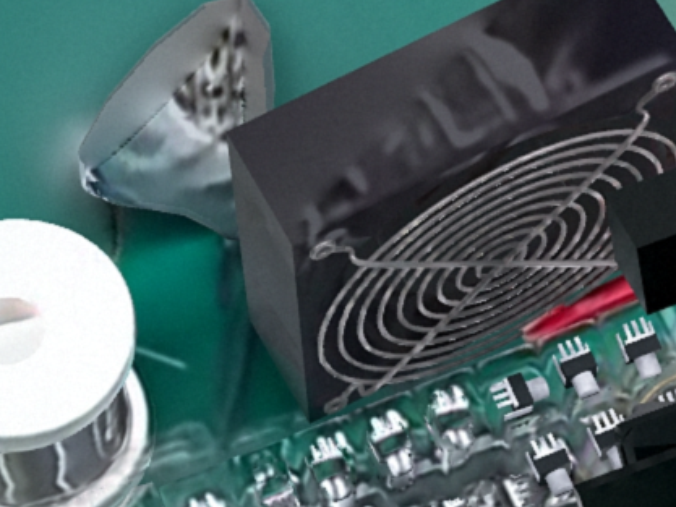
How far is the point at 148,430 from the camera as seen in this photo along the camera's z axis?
1.154m

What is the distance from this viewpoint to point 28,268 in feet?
3.670

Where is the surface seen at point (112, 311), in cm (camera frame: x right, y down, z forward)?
(-6.2, 1.6, 111.0)

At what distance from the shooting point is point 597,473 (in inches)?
45.10

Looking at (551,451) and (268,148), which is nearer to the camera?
(268,148)

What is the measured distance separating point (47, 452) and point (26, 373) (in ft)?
0.085

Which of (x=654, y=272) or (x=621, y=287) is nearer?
(x=654, y=272)

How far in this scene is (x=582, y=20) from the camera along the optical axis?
3.548ft

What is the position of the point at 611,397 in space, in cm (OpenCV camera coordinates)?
(7.8, 4.1, 115.4)

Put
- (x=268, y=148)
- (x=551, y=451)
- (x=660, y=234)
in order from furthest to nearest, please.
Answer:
1. (x=551, y=451)
2. (x=268, y=148)
3. (x=660, y=234)

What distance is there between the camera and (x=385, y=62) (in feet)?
3.536

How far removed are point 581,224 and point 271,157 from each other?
10.4 cm

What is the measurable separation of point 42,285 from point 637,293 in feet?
0.606

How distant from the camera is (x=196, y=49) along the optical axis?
1.195 meters

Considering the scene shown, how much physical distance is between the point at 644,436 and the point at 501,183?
88 millimetres

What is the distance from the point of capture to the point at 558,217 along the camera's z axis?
1112 millimetres

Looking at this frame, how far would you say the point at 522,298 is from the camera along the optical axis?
1.147m
